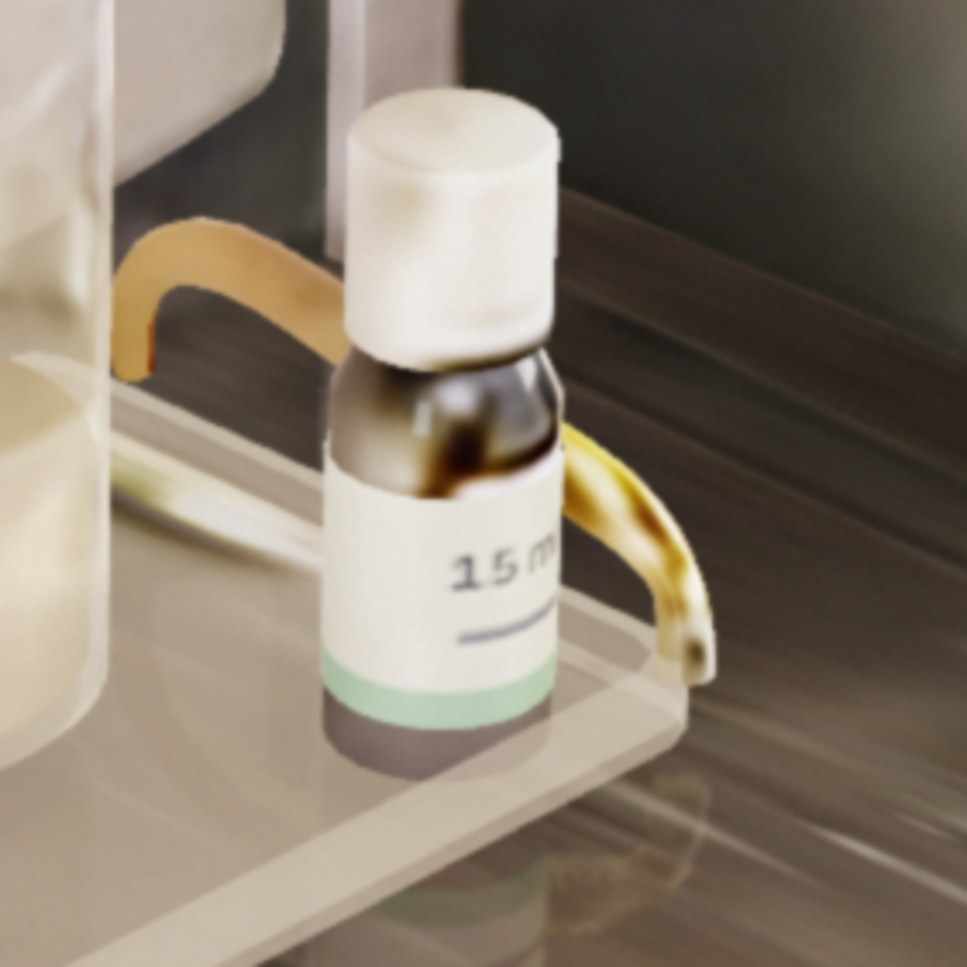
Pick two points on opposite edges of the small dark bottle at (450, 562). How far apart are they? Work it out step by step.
Actual size ≈ 2.6 cm
Edges: (324, 558), (557, 567)
Size in pixels = sqrt((557 - 324)^2 + (567 - 558)^2) = 233 px
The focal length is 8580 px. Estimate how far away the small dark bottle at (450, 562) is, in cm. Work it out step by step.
Depth = focal length * actual size / size in pixels = 8580 * 2.6 / 233 = 95.7 cm
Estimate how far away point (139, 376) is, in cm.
102.9
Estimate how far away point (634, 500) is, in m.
0.971
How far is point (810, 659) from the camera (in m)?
0.998
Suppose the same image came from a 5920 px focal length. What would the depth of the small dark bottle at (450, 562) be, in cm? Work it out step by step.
Depth = focal length * actual size / size in pixels = 5920 * 2.6 / 233 = 66.1 cm
